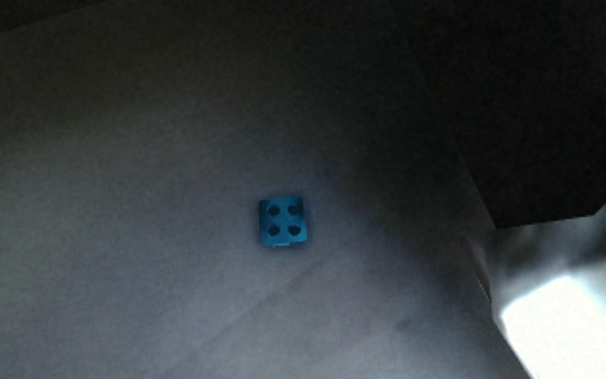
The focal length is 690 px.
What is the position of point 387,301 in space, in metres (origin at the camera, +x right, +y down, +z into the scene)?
(0.082, 0.108, 0.662)

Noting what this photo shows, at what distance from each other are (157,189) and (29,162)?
127 mm

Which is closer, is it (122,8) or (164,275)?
(164,275)

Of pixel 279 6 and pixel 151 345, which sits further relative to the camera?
pixel 279 6

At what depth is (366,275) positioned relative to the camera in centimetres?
66.8

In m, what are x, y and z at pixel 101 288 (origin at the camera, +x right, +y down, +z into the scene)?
(-0.189, 0.094, 0.657)

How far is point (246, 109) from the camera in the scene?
707 millimetres

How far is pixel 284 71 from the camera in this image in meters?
0.719

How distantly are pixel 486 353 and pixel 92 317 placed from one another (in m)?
0.374

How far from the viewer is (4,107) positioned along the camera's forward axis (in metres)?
0.700

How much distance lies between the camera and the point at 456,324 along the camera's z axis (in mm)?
658

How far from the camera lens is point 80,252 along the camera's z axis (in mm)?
665

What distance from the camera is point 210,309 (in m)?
0.655

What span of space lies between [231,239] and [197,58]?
194 mm

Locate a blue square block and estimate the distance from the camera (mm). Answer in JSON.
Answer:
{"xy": [288, 219], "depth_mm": 669}

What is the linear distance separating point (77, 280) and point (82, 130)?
15.0 cm

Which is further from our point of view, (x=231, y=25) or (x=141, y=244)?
(x=231, y=25)

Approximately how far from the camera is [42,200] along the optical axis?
0.677 metres
